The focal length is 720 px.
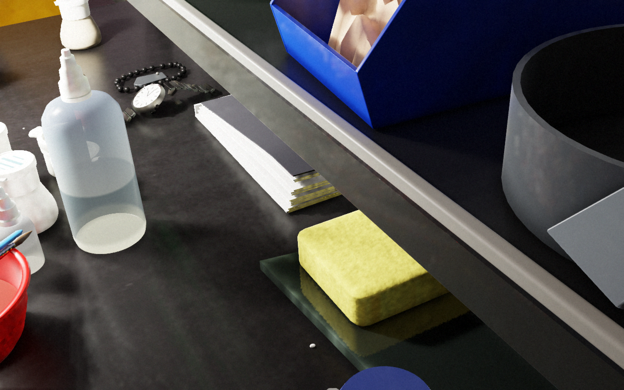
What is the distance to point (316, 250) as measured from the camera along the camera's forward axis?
1.610 feet

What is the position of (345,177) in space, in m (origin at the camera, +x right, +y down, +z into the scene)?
(0.017, -0.009, 0.371)

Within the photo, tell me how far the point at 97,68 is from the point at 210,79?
149 millimetres

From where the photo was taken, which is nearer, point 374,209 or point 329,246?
point 374,209

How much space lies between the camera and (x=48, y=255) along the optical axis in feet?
1.837

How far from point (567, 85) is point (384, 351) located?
0.205m

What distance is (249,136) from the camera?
0.643 m

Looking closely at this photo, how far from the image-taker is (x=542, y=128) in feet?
0.788

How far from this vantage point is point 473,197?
0.283 metres

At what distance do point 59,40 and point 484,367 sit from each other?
2.446 feet

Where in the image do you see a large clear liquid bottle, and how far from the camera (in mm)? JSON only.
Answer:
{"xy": [98, 228], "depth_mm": 539}

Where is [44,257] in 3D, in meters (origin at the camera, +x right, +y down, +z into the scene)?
(-0.207, 0.048, 0.558)

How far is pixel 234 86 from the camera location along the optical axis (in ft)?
1.575

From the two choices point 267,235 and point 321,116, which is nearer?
point 321,116

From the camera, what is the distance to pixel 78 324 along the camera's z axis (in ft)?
1.615

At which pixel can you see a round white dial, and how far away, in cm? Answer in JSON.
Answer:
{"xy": [142, 102], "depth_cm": 74.6}

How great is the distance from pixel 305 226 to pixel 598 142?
0.295m

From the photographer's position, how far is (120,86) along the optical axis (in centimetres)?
80.1

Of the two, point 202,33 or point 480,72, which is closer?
point 480,72
